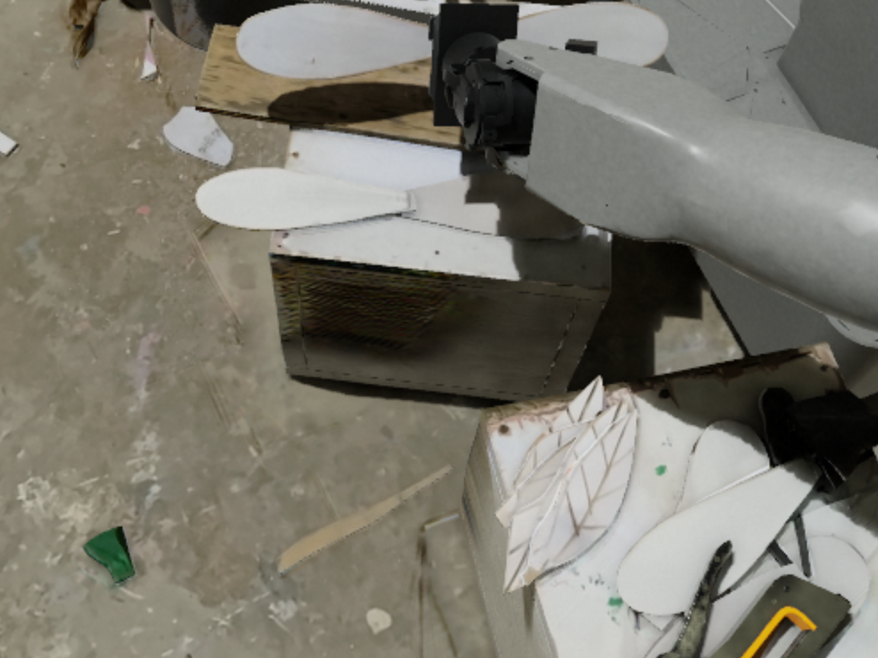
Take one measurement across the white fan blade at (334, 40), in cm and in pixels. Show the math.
Actual span ≈ 6.5 cm
Edge pixels: (334, 5), (334, 78)
Span in pixels = 78 − 5 = 73 px
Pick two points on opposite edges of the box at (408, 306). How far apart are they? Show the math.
Actual span ≈ 31.3 cm
Edge pixels: (275, 300), (600, 315)
Span in pixels = √((600 − 275)² + (315 − 300)²) = 325 px
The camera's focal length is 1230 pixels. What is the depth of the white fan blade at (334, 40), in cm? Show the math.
Distance = focal length × actual span / span in pixels = 1230 × 6.5 / 73 = 109.5 cm
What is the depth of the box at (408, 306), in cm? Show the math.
Distance = focal length × actual span / span in pixels = 1230 × 31.3 / 325 = 118.5 cm
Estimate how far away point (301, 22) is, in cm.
108.5
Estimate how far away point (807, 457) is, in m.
1.029
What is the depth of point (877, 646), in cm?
97.2
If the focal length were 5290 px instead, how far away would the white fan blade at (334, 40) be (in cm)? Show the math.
Distance = focal length × actual span / span in pixels = 5290 × 6.5 / 73 = 471.0 cm
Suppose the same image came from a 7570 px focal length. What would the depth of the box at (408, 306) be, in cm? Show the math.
Distance = focal length × actual span / span in pixels = 7570 × 31.3 / 325 = 729.0 cm
